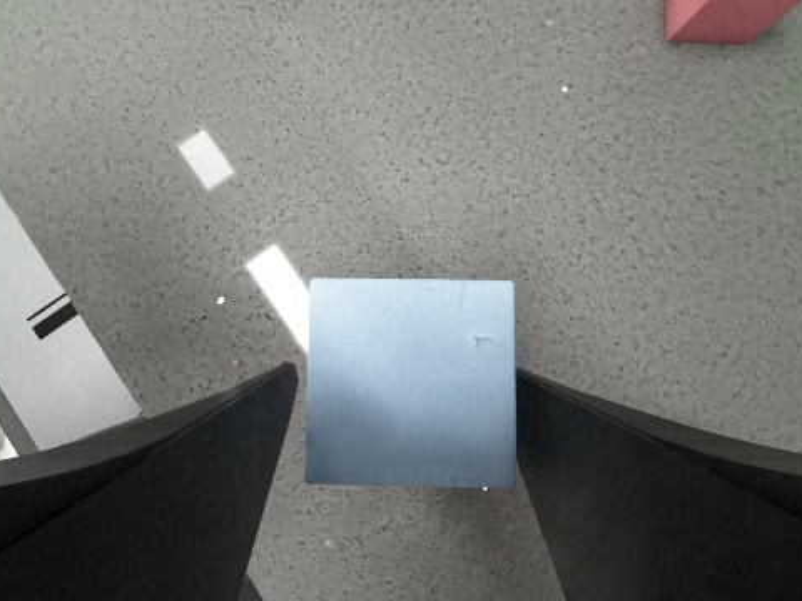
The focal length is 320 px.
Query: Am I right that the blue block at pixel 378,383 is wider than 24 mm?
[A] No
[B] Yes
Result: [B]
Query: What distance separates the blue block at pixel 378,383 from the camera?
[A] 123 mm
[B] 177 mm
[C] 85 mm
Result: [C]
